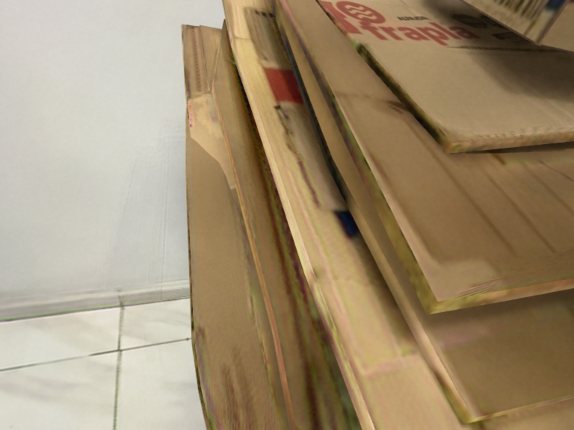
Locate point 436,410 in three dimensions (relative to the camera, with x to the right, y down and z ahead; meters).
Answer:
(0.053, 0.069, 0.113)

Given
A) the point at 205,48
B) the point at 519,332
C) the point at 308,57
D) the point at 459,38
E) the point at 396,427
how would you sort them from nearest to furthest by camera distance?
1. the point at 396,427
2. the point at 519,332
3. the point at 308,57
4. the point at 459,38
5. the point at 205,48

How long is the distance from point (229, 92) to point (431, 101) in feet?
0.582

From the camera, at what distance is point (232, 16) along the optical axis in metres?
0.311

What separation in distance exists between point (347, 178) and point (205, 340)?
0.108m

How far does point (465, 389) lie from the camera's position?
114 millimetres

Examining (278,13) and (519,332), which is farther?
(278,13)

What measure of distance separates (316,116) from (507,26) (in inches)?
4.72

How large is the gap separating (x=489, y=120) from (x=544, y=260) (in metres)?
0.082

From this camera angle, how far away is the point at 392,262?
0.463 ft

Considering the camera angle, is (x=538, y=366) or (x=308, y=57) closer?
(x=538, y=366)

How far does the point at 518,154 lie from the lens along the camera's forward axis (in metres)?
0.164

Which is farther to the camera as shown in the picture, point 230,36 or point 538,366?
point 230,36

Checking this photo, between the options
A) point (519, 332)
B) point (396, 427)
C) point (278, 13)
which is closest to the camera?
point (396, 427)

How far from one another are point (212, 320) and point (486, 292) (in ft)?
0.407

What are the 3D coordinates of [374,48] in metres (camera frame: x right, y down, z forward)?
(0.052, -0.100, 0.194)

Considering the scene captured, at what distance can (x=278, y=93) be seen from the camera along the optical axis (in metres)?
0.240

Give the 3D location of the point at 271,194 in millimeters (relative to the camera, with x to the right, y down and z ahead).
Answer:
(-10, -14, 217)

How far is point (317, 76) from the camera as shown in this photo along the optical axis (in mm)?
168

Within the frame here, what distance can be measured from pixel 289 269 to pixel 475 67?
179 millimetres

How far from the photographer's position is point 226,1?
324mm

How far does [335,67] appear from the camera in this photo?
17.2 cm

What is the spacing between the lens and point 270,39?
0.992 ft
